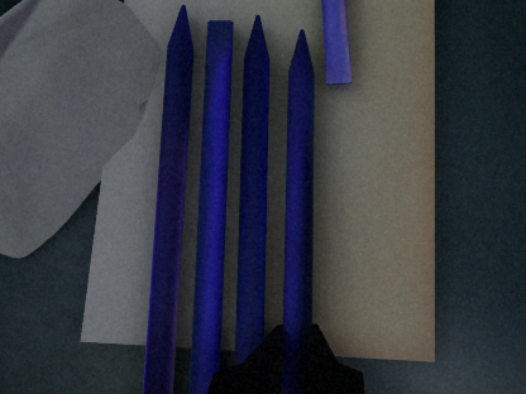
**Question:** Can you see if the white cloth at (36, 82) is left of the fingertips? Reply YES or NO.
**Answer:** YES

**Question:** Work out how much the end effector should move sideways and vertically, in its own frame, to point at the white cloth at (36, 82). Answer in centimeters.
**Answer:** left: 7.9 centimeters / up: 6.6 centimeters

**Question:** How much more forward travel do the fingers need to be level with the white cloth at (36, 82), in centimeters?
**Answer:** 3.3 centimeters

